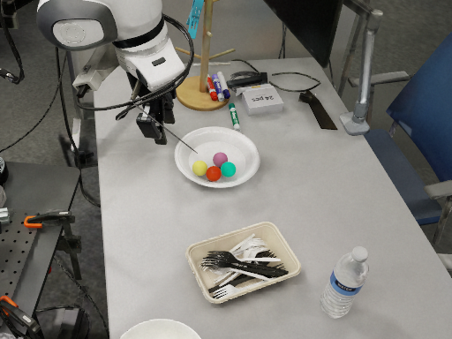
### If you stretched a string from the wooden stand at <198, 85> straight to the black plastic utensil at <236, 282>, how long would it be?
0.71 m

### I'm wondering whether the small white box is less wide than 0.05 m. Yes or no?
no

